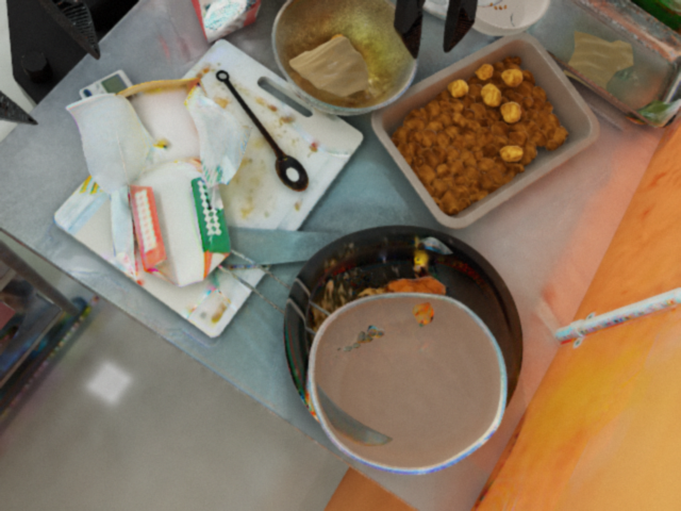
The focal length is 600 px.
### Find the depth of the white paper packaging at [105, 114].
67.8 centimetres

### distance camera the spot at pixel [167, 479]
142.5 centimetres

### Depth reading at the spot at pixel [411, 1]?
70.5 centimetres

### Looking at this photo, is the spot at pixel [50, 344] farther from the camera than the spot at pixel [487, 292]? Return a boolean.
True

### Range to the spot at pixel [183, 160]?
77.0 centimetres

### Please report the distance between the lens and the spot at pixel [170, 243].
72.8 centimetres

